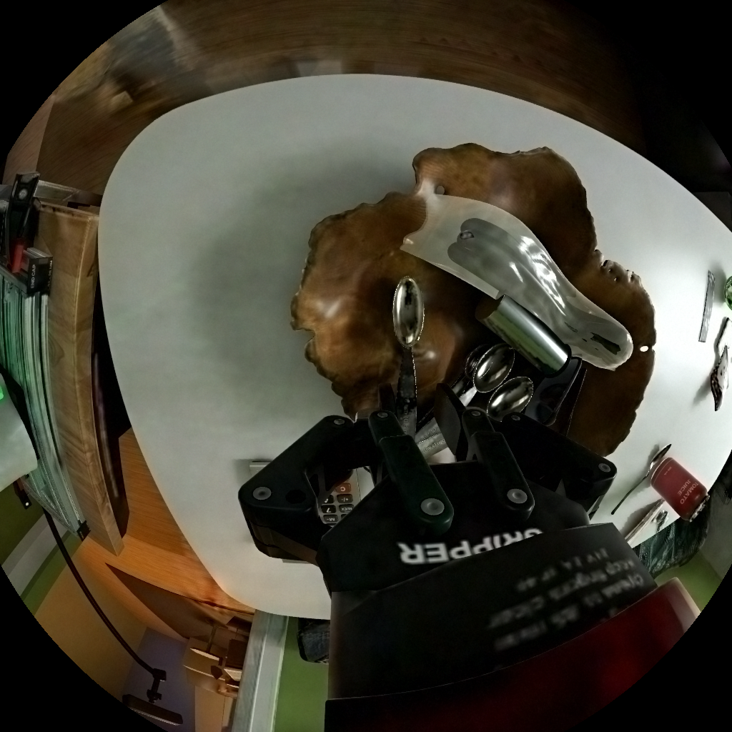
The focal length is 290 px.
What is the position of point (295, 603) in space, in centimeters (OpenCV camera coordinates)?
(-12.2, 41.2, 36.7)

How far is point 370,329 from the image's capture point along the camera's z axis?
0.574ft

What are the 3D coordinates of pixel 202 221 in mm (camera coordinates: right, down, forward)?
(-128, -113, 179)

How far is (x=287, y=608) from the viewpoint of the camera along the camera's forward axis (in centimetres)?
37.7

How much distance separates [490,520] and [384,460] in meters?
0.040

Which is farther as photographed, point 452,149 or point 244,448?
point 244,448

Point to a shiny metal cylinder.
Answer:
(546,360)

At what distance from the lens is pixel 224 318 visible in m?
0.207

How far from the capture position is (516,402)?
210 mm

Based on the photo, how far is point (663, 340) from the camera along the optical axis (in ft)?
0.714

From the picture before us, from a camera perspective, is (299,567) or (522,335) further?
(299,567)

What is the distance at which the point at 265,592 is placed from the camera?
0.355m

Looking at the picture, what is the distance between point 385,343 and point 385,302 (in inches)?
1.01

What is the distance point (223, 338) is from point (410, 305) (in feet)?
0.488

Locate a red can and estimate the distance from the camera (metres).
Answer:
(668, 485), 0.255 metres

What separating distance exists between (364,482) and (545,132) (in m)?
0.366

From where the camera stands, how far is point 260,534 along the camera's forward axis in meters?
0.072

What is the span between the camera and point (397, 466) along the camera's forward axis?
0.082 meters
